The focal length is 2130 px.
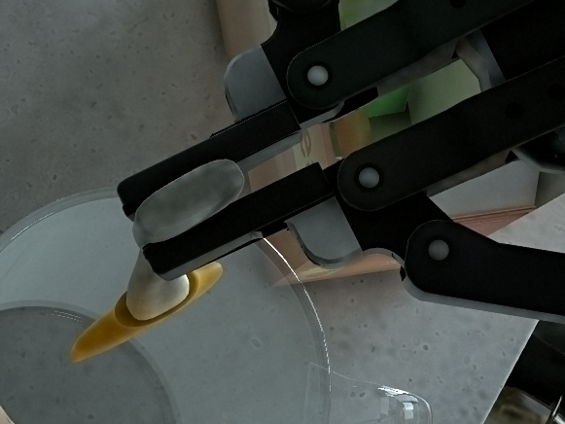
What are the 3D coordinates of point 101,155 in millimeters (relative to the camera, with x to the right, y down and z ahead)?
(-69, -22, 814)

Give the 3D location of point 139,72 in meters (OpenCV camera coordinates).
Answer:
(-0.055, -0.054, 0.825)

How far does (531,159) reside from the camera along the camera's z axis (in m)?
0.42

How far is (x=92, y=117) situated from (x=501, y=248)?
428 millimetres

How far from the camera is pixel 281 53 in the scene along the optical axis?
415 mm

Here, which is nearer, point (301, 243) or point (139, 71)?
point (301, 243)

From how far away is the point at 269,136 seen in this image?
411 millimetres

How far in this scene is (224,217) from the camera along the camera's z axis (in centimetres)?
40.9

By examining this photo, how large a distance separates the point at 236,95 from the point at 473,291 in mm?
60

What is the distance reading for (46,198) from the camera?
80.5 cm

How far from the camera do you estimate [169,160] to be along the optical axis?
41.1 cm

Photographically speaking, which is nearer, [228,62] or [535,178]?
[535,178]

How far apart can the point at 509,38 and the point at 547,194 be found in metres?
0.33

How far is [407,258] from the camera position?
1.332ft

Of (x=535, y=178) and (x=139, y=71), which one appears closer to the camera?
(x=535, y=178)

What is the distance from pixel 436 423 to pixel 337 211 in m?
0.42

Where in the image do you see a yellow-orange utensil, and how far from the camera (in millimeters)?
[140,315], 537 millimeters

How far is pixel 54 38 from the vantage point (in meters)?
0.82
